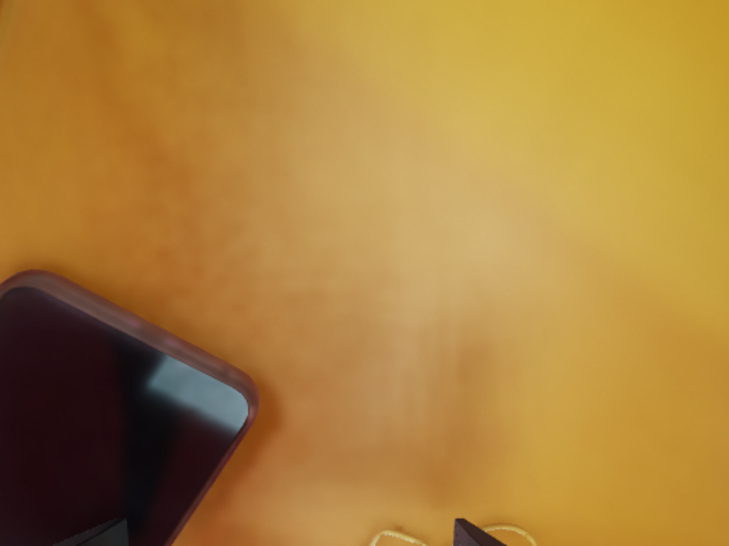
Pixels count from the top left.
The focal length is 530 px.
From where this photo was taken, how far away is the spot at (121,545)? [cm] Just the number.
15.2
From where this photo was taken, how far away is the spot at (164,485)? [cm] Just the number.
15.5
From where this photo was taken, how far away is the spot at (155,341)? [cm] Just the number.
13.8
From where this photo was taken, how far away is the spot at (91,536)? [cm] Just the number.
13.5
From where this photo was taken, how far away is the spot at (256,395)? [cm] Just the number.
14.9
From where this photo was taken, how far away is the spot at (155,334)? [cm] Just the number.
13.9
